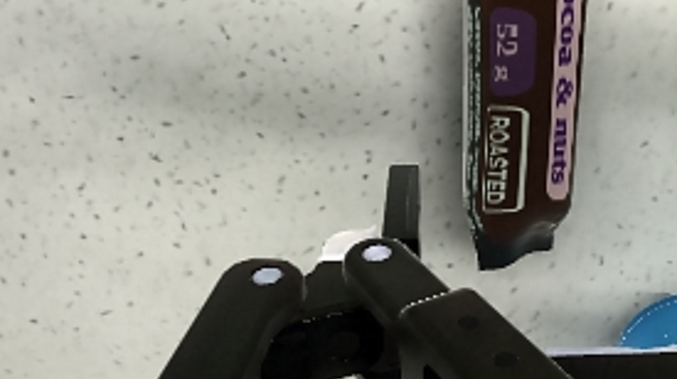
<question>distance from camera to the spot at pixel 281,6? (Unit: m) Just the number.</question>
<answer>0.235</answer>
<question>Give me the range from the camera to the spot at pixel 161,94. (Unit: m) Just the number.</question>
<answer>0.253</answer>
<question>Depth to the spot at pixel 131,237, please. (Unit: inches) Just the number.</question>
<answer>11.0</answer>
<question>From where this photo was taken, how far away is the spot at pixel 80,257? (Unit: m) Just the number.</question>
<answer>0.286</answer>
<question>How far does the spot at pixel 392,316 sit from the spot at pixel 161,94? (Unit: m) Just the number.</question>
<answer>0.168</answer>
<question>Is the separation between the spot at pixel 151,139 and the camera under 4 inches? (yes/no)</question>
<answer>No</answer>
